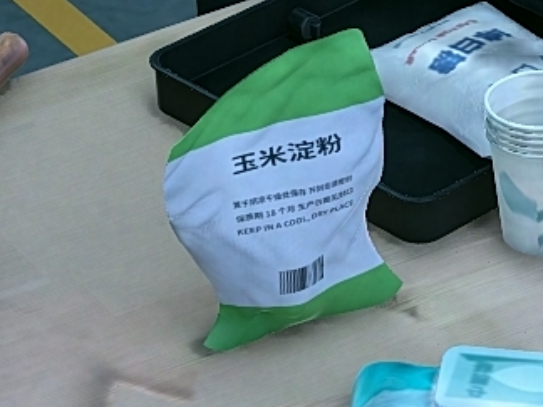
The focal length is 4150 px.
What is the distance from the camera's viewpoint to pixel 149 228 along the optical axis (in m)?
2.688

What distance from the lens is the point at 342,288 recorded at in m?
2.577

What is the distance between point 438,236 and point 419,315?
8.7 centimetres

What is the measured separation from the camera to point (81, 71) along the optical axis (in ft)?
9.411

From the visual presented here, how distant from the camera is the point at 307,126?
98.96 inches

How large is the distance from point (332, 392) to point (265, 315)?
0.253 ft

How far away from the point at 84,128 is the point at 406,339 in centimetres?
34.6

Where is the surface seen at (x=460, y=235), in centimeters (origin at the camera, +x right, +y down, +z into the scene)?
(12.1, 2.0, 266.2)

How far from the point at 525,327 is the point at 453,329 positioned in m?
0.045

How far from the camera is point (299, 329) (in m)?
2.578

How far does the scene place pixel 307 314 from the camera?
256.6 cm

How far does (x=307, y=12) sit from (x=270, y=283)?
384 millimetres

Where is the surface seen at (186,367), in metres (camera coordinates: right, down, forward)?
(-0.052, 0.101, 2.547)

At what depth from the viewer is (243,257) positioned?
99.59 inches

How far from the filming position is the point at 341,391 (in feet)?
8.258

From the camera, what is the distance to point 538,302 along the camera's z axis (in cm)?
259.0

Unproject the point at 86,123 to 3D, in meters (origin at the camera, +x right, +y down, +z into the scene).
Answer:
(-0.125, -0.054, 2.807)

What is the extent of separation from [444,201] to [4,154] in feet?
1.049
